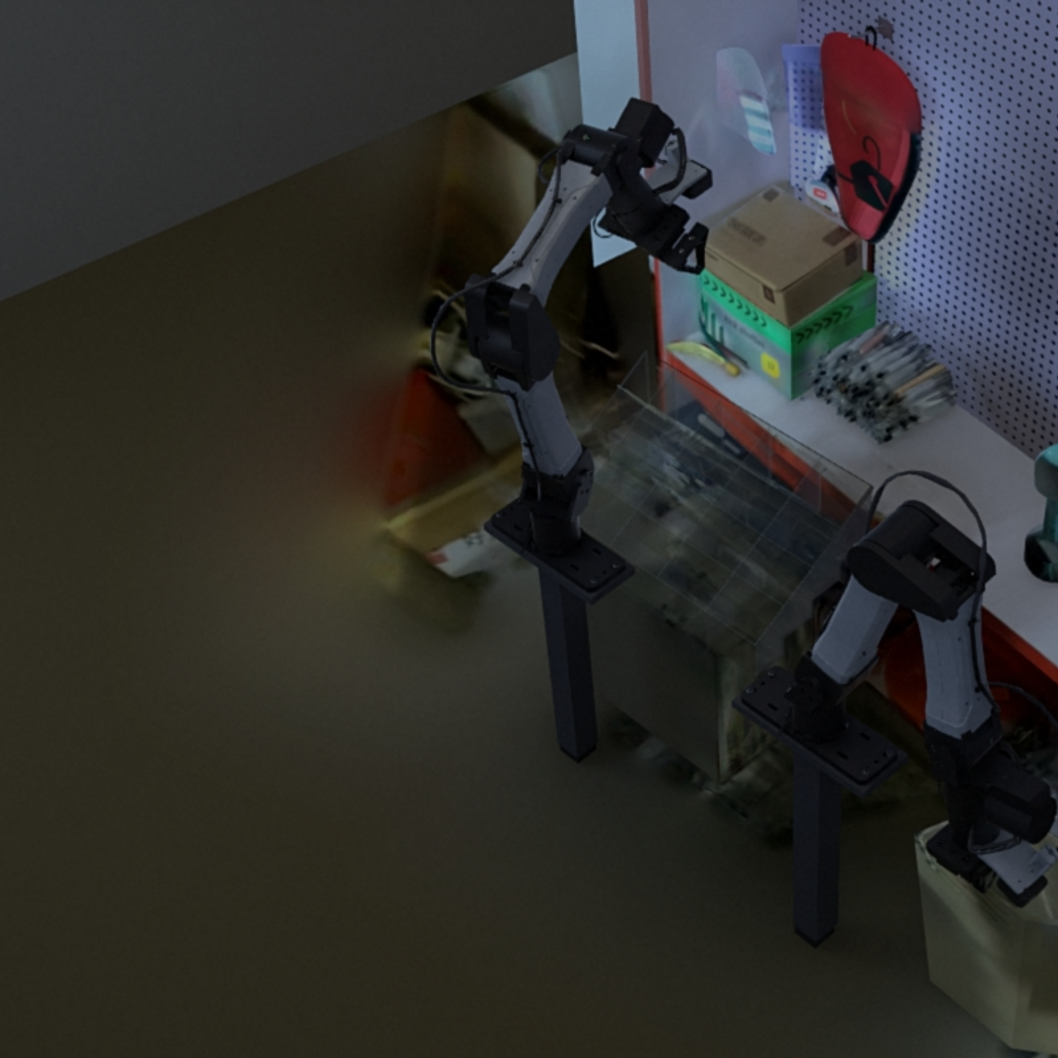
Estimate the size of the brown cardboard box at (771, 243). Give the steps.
Actual span ≈ 20.1 cm
Edge pixels: (731, 213), (841, 295)
Span in pixels = sqrt((841 - 731)^2 + (295 - 213)^2) = 137 px
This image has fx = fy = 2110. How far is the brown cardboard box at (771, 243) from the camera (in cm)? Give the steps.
Distance = focal length * actual span / span in pixels = 2110 * 20.1 / 137 = 309.6 cm
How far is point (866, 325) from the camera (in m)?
3.02
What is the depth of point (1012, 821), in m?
2.30
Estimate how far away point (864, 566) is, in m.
2.21
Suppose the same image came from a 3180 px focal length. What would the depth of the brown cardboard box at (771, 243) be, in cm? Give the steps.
Distance = focal length * actual span / span in pixels = 3180 * 20.1 / 137 = 466.6 cm
